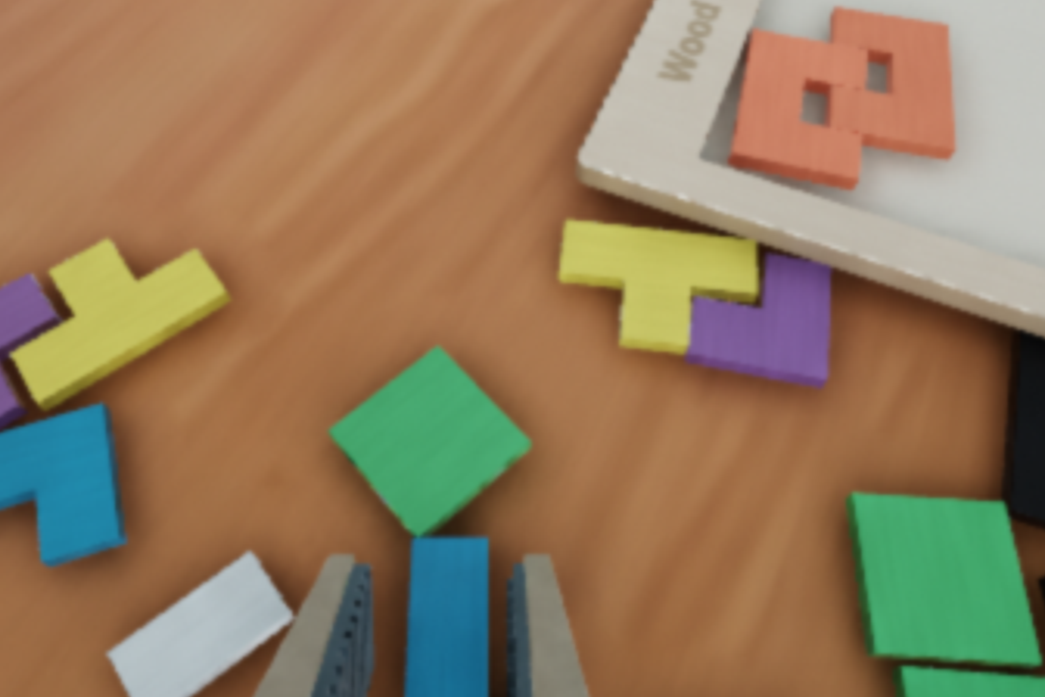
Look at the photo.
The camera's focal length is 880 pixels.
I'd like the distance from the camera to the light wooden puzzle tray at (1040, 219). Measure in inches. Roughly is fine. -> 8
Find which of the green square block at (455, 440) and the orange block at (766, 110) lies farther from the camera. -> orange block
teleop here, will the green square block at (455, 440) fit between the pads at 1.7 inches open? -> yes
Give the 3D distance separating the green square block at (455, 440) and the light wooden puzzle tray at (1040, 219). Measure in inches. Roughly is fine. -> 6
